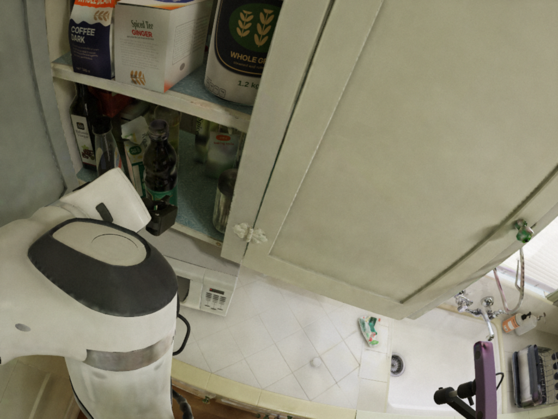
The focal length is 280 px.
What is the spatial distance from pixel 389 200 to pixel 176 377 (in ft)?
2.374

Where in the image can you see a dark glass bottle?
(157,155)

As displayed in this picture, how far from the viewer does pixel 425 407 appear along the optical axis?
84.2cm

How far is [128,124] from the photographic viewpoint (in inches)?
20.82

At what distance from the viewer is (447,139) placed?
28.7cm

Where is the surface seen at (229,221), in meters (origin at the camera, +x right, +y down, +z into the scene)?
(-0.087, 0.022, 0.495)

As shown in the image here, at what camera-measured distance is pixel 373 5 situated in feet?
0.685

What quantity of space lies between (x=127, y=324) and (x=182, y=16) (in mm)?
367

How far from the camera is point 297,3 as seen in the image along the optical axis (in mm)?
227

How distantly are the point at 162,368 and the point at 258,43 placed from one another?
1.184ft

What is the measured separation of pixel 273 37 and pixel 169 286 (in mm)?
253

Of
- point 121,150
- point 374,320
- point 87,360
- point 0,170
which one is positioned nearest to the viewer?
point 87,360

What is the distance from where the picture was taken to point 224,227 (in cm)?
58.1

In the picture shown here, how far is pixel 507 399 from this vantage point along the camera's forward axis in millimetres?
812

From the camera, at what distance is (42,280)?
126 mm

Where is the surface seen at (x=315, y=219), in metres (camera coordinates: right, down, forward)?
(0.057, 0.015, 0.442)

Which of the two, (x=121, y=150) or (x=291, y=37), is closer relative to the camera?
(x=291, y=37)

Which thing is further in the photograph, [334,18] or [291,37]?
[291,37]
